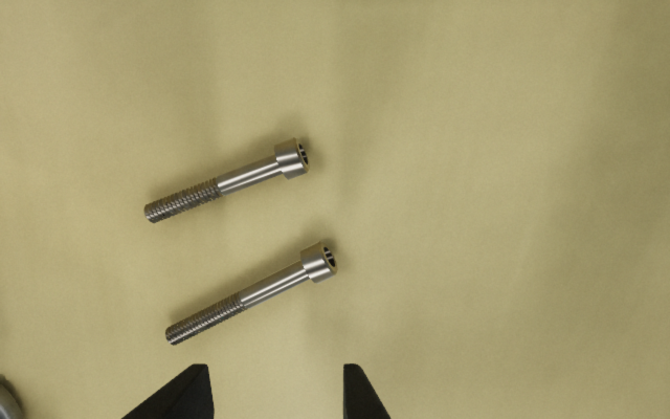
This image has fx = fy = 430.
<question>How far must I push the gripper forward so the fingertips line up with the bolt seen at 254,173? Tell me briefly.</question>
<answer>2.5 cm forward.</answer>
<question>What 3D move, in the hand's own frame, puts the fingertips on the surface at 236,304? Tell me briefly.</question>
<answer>Should be 1.4 cm left, 0.2 cm up and 2.5 cm forward.</answer>
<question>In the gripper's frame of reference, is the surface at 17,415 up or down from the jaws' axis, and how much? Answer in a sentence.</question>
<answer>For the arm to point straight at the surface at 17,415, its up/down shift in the gripper frame is 3.7 cm down.</answer>
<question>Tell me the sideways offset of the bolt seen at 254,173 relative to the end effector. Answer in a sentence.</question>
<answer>It's 0.6 cm left.</answer>
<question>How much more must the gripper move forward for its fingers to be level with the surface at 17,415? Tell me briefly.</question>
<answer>Approx. 2.7 cm.</answer>
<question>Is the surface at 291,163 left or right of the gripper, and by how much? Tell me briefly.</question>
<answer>Just about 0.2 cm right.</answer>
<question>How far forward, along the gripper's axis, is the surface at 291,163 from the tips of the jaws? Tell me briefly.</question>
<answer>About 2.3 cm.</answer>
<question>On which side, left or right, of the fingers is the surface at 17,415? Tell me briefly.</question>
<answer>Left, judging by the image.</answer>
